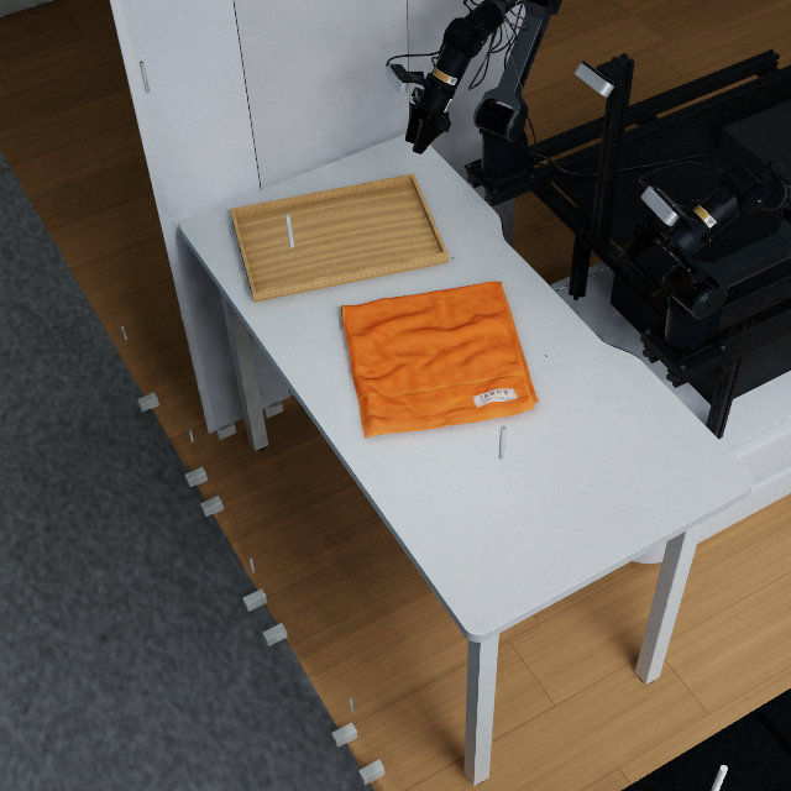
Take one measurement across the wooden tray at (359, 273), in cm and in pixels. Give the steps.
True size ≈ 40.0 cm
Endpoints: (257, 294), (448, 255)
Size in pixels = √((448 - 257)² + (294 - 255)²) = 195 px
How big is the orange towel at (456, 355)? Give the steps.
True size ≈ 33.4 cm
Endpoints: (351, 373), (521, 344)
Size in pixels = √((521 - 351)² + (373 - 344)²) = 172 px
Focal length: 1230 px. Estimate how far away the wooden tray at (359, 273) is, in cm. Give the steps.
Depth = focal length × true size / size in pixels = 1230 × 40.0 / 195 = 252.3 cm
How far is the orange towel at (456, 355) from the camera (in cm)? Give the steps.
Depth = focal length × true size / size in pixels = 1230 × 33.4 / 172 = 238.8 cm
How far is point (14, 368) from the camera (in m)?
3.402
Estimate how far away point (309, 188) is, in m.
2.717
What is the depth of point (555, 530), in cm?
210.9
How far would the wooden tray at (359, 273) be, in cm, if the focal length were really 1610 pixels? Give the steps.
Depth = focal length × true size / size in pixels = 1610 × 40.0 / 195 = 330.3 cm
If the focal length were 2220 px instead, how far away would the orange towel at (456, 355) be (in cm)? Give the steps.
Depth = focal length × true size / size in pixels = 2220 × 33.4 / 172 = 431.1 cm
